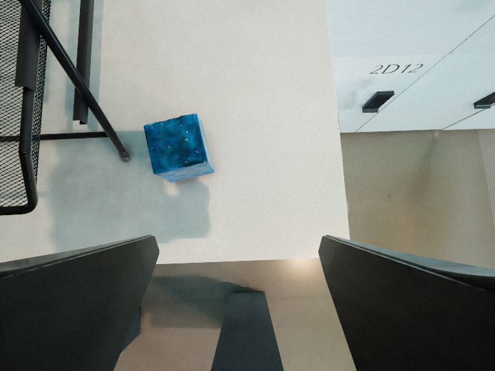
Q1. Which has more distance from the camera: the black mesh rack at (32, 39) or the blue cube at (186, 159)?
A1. The blue cube

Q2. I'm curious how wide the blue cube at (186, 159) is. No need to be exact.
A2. Approx. 3in

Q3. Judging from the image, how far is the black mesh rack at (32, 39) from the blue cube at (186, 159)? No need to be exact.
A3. Approx. 6in

